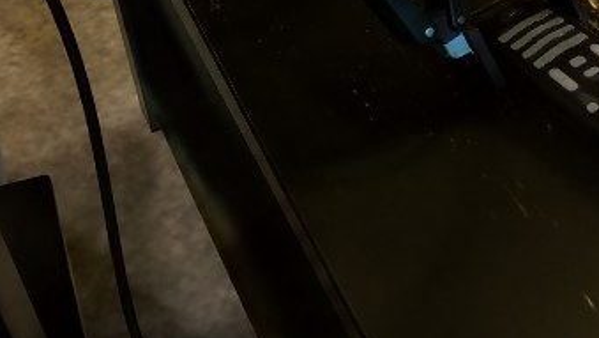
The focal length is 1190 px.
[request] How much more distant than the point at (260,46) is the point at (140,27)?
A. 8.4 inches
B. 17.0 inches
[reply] B.
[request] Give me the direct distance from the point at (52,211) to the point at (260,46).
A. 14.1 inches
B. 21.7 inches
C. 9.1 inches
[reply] A.
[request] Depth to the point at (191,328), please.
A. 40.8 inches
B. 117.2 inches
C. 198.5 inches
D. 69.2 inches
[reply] A.
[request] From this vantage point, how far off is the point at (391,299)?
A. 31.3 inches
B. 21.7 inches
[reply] B.
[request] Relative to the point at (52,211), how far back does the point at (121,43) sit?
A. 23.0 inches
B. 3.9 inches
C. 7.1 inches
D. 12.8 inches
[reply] D.
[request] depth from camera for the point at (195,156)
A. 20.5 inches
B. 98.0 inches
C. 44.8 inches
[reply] C.
